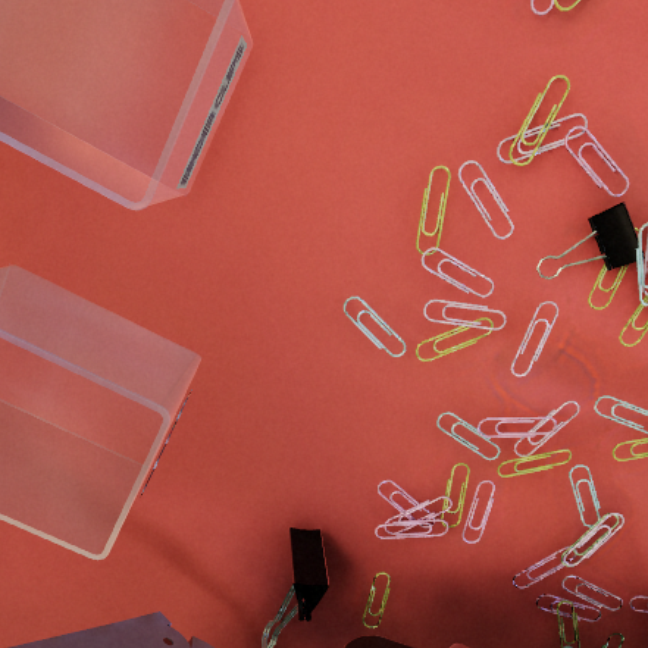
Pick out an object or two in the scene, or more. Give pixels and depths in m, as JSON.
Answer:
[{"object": "large black binder clip", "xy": [303, 575], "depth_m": 0.205}]

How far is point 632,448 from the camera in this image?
0.737 ft

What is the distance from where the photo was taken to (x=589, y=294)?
21.3cm

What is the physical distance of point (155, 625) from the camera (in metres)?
0.148

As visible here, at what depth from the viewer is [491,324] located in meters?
0.214

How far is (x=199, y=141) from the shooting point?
172 millimetres

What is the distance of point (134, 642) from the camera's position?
136 mm
